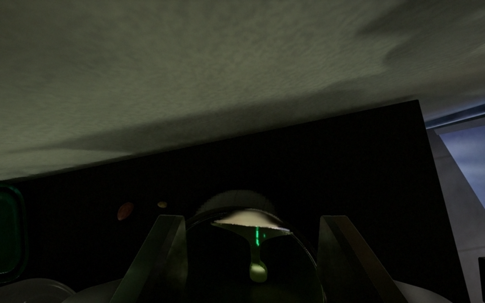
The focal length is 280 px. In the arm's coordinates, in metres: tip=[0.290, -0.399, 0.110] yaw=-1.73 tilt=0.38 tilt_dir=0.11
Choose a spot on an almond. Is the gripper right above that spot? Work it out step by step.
Almond: pixel (129, 205)
Going straight down, the gripper lands at: (258, 218)
Gap right in the picture ≈ -0.120 m
Gap up in the picture ≈ -0.010 m (measured parallel to the ground, though from here the point appears above the landing spot)
Picture right, in the arm's axes = (cos(yaw), sin(yaw)) = (cos(-1.73), sin(-1.73)) = (-0.159, -0.987)
Picture up, in the arm's axes = (-sin(yaw), cos(yaw)) = (0.987, -0.159)
Move = gap right · picture right + gap up · picture up = -0.120 · (-0.159, -0.987) + (-0.010) · (0.987, -0.159) = (0.009, 0.120) m
Target = tip + move = (0.290, -0.399) + (0.009, 0.120) = (0.299, -0.279) m
Distance to move = √(0.009² + 0.120²) = 0.120 m
Lined up (within 0.02 m)? 0.120 ≥ 0.02, so no
